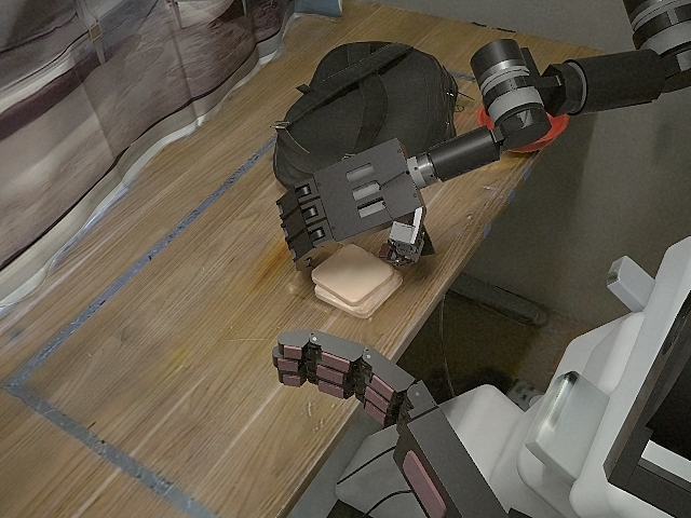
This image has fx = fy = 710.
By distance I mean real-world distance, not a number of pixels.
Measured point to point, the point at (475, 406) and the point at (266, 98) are 0.78 meters apart.
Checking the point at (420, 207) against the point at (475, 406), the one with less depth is the point at (420, 207).
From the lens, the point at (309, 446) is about 0.92 meters away.
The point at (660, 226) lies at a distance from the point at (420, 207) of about 1.06 meters.
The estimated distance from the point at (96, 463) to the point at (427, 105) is 0.83 meters.
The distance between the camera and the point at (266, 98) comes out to 1.53 meters.
